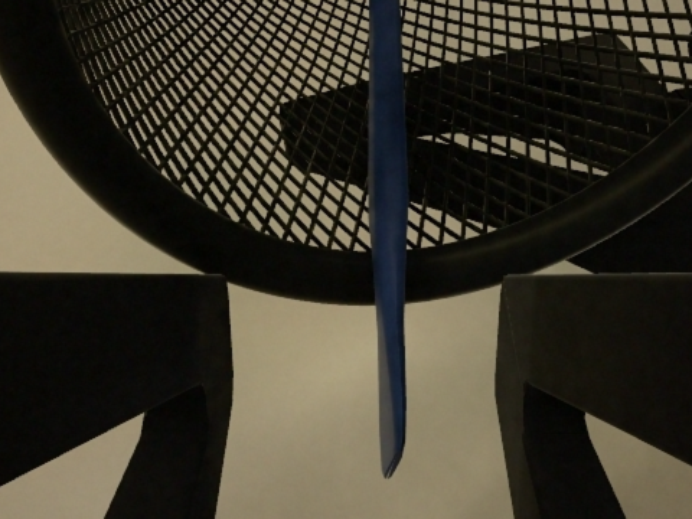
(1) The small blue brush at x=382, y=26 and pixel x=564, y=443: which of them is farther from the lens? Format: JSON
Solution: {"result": "small blue brush at x=382, y=26"}
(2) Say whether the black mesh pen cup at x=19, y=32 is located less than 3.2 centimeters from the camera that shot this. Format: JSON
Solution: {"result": false}
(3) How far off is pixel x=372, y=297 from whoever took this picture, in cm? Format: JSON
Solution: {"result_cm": 9.5}
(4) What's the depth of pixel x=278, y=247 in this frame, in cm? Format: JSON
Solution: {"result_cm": 9.0}
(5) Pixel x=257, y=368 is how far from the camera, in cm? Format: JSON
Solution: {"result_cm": 23.3}
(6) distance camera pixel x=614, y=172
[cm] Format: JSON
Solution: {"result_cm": 10.0}
